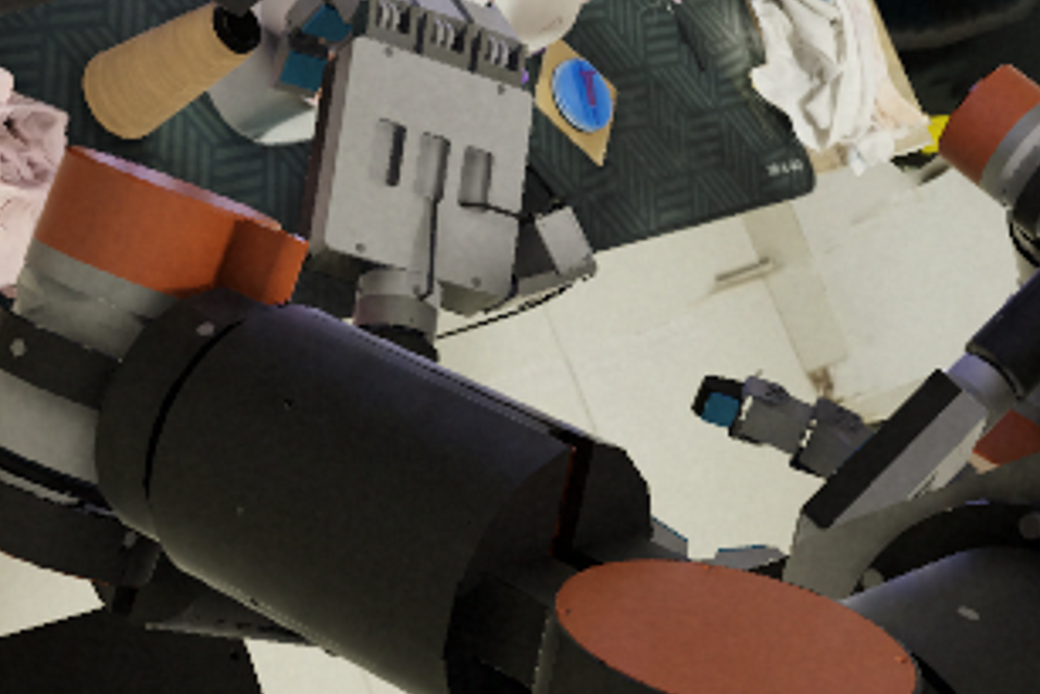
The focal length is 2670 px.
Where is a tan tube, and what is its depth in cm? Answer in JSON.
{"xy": [194, 59], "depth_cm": 146.3}
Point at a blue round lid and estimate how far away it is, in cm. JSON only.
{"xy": [580, 120], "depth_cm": 185.0}
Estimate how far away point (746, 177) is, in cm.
201.1
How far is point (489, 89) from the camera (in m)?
1.341
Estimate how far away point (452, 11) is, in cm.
136.8
